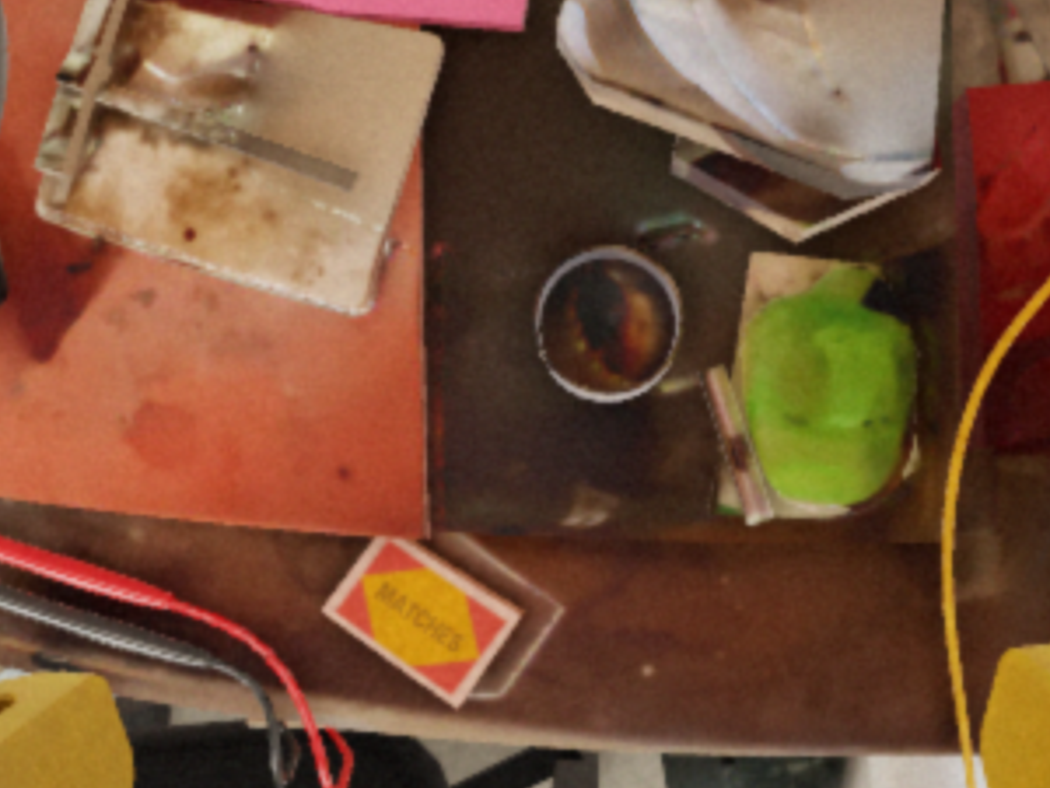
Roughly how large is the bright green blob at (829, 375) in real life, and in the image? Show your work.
Real size ≈ 6.8 cm
Edges: (829, 274), (829, 504)
Size in the image = 504 - 274 = 230 px
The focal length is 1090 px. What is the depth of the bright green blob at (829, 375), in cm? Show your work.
Distance from the camera = focal length * real size / size in the image = 1090 * 6.8 / 230 = 32.2 cm
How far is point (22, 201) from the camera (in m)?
0.343
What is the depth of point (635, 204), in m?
0.333
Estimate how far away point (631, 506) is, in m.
0.317
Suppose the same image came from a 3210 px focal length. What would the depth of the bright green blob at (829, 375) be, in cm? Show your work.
Distance from the camera = focal length * real size / size in the image = 3210 * 6.8 / 230 = 94.9 cm
